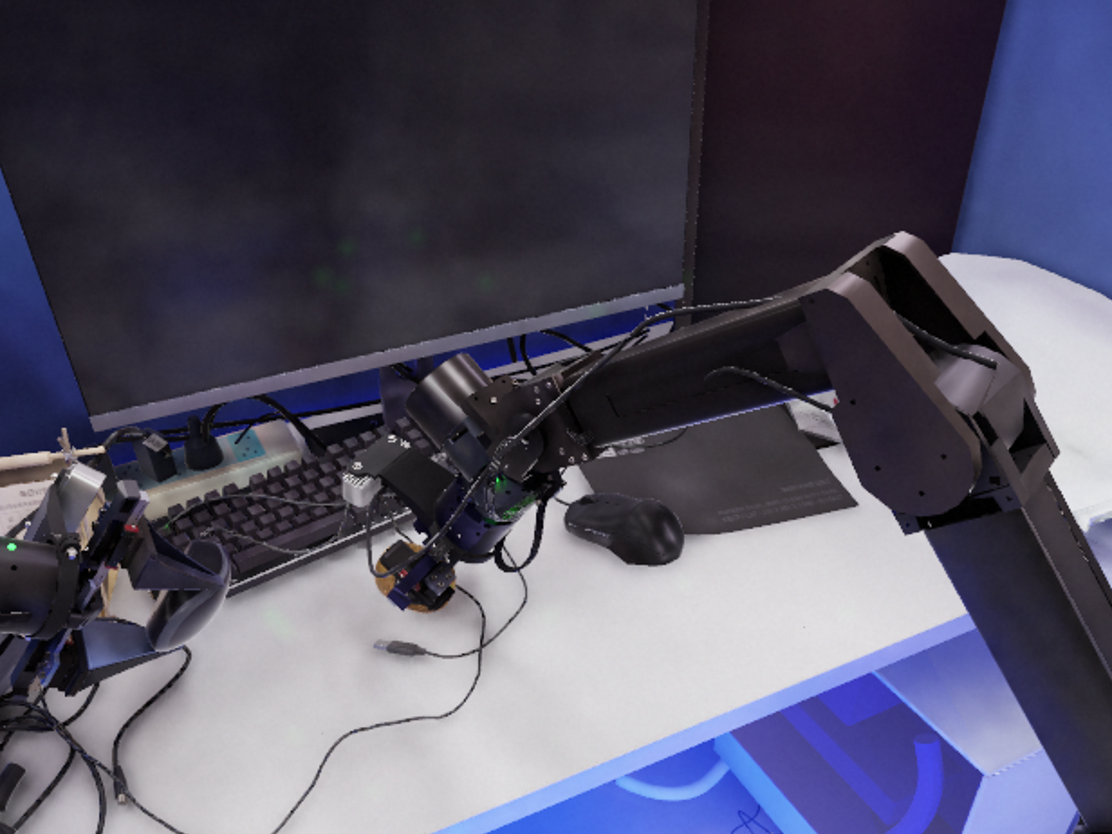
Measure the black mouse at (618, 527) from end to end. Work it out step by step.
Physical size ≈ 11.5 cm
Edge pixels: (563, 519), (684, 538)
Apparent size = √((684 − 563)² + (538 − 519)²) = 122 px
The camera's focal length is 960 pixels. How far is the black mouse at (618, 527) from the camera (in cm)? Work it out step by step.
Distance from the camera = focal length × physical size ÷ apparent size = 960 × 11.5 ÷ 122 = 90.5 cm
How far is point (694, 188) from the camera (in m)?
1.00
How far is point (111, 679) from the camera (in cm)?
80.3
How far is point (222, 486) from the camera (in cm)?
99.4
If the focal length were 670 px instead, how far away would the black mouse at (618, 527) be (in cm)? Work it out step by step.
Distance from the camera = focal length × physical size ÷ apparent size = 670 × 11.5 ÷ 122 = 63.2 cm
